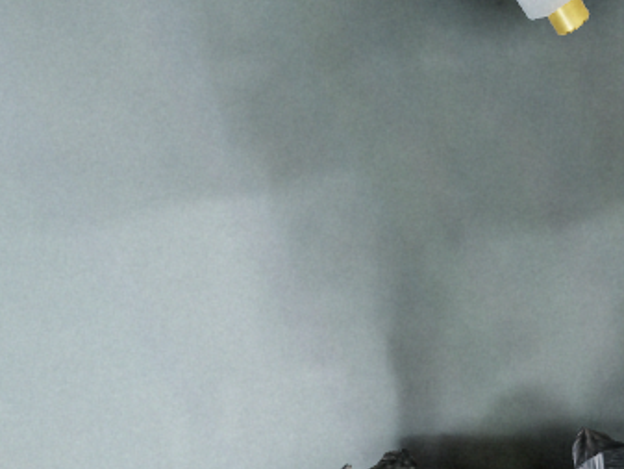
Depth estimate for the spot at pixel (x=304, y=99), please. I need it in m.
around 0.126 meters
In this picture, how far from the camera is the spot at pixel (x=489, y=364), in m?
around 0.137 meters
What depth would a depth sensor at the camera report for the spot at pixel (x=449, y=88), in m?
around 0.124 meters
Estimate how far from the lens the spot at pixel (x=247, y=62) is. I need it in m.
around 0.126 meters
